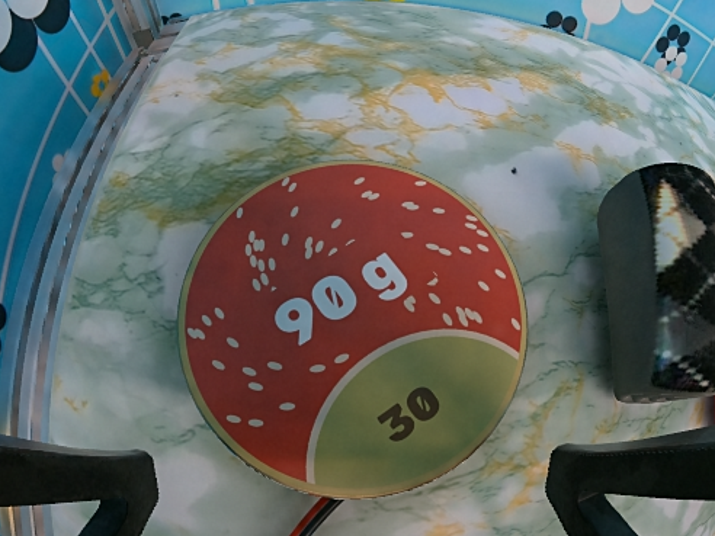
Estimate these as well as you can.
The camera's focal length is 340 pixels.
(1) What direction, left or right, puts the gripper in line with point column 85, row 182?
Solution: left
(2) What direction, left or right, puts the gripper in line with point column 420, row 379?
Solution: right
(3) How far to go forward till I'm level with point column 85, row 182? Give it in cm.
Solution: about 8.9 cm
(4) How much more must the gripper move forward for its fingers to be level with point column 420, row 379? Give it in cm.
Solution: about 1.7 cm
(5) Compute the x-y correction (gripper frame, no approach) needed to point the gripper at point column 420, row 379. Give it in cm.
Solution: right by 1.6 cm; up by 2.2 cm
